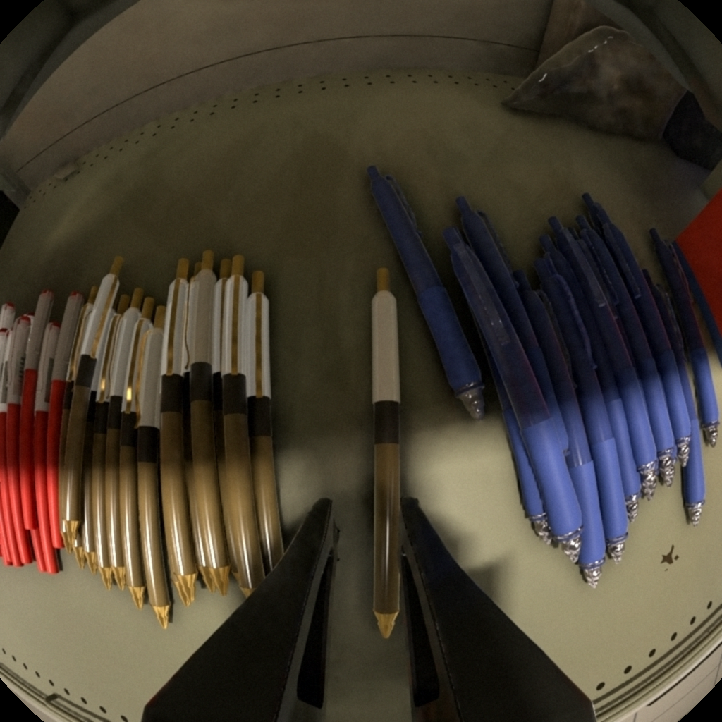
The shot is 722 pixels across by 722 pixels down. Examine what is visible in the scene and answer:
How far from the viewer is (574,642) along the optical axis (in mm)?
83

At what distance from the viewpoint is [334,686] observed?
8.5 centimetres

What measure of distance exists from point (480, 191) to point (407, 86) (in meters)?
0.150

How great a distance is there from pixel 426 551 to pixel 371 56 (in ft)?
1.173

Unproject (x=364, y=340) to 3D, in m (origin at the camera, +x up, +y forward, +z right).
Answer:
(0.008, 0.133, 0.001)

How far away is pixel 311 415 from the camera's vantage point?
0.123 metres

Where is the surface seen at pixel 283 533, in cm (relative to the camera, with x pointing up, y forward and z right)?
(-6.3, 10.8, -2.8)

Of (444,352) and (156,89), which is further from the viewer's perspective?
(156,89)

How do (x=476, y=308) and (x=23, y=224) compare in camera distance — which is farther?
(x=23, y=224)

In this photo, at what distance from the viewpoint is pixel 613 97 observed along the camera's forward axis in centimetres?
16.4

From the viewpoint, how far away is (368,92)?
8.24 inches

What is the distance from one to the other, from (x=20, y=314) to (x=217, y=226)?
18.2cm

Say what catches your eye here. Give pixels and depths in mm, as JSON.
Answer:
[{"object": "gold tipped pen", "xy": [383, 441], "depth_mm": 110}, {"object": "blue pen", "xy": [462, 357], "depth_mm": 117}]

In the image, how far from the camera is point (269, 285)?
0.144 meters

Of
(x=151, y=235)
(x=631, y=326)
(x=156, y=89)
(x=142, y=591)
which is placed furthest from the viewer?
(x=156, y=89)

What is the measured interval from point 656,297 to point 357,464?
17.6 centimetres

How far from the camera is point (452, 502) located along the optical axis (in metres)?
0.110

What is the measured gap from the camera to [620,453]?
0.103 m
